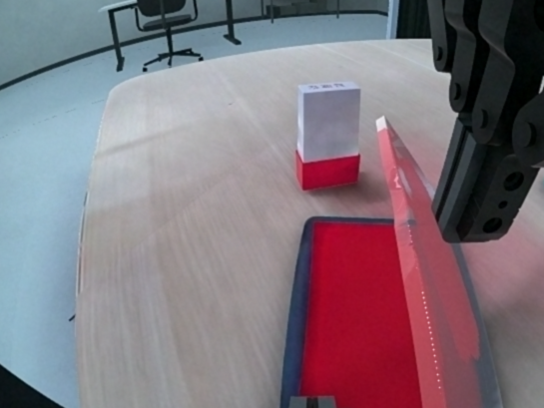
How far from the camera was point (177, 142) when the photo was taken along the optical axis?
0.274 metres

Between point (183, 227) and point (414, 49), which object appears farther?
point (414, 49)

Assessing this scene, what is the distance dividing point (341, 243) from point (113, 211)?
5.91 inches

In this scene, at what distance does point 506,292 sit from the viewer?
13.5cm

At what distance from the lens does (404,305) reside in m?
0.131

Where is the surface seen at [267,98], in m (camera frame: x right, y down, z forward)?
(-0.006, -0.110, 0.334)

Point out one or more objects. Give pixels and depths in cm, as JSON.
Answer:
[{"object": "white stamp", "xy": [327, 143], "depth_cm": 19.2}]

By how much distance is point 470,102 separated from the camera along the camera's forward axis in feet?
0.240

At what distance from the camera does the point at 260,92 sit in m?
0.349

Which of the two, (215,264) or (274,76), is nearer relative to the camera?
(215,264)

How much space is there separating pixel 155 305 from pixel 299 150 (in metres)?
0.122

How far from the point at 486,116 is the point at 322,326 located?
10.1cm

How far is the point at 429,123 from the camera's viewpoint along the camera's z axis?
0.905 feet

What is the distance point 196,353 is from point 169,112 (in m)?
0.263

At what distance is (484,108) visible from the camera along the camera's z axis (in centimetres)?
6.4

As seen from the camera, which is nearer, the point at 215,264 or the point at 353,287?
the point at 353,287

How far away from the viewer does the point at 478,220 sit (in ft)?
0.257

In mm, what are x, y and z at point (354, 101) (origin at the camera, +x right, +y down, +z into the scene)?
(46, -58, 177)
